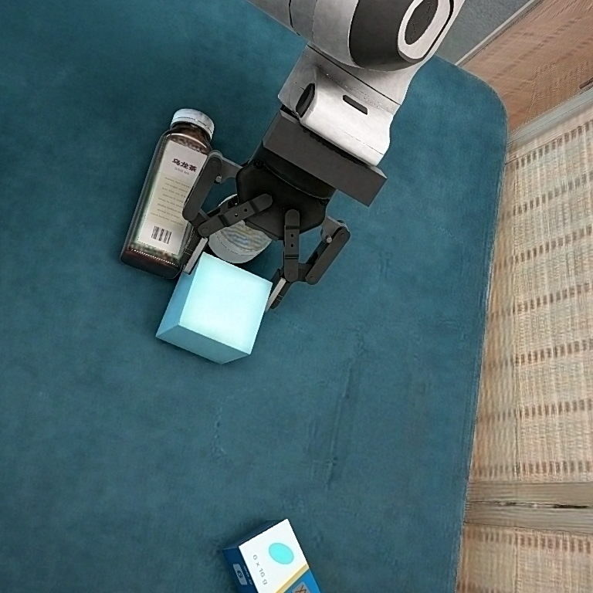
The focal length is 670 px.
lens-to-light blue cube @ (225, 308) distance	57.8 cm
distance from camera to the round jar @ (215, 244)	64.9 cm
measured depth of the surface at (193, 247)	57.9 cm
